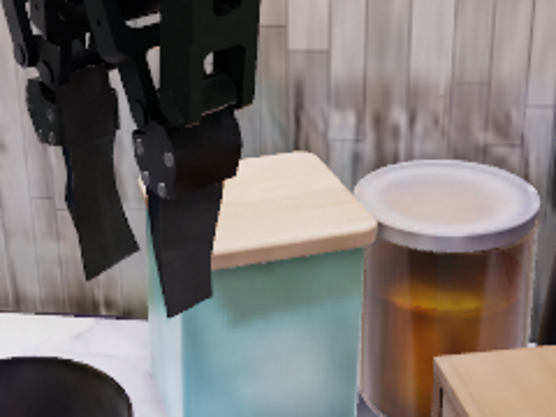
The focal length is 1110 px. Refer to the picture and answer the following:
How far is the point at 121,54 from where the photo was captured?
0.33 metres

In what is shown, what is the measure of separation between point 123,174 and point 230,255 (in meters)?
0.19

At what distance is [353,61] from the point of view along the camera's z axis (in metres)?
0.72

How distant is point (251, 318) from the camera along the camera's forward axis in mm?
635

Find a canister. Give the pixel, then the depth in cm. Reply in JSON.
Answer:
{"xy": [251, 348], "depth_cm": 64.3}

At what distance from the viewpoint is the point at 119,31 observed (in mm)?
329

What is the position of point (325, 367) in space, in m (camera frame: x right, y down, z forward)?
(0.027, 0.092, 0.664)

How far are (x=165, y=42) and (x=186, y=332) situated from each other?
0.34m

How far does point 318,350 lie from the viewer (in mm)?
658

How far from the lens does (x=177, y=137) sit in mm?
331

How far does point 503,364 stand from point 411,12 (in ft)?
0.84

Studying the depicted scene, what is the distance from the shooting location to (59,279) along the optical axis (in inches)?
32.00

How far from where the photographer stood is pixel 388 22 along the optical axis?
0.71 meters

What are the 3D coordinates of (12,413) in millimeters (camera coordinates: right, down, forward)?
(-111, 86, 458)
